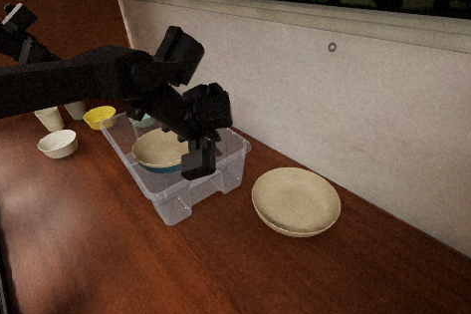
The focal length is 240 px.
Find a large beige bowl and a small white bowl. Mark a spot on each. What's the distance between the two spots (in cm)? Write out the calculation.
Large beige bowl: at (290, 209), depth: about 59.3 cm
Small white bowl: at (54, 147), depth: about 85.1 cm
Difference across the image: about 78.1 cm
Depth difference = 85.1 - 59.3 = 25.8 cm
Total distance = sqrt(difference across the image^2 + depth difference^2) = sqrt(78.1^2 + 25.8^2) = 82.3 cm
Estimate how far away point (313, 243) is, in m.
0.530
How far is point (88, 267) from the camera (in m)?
0.520
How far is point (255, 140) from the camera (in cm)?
82.1
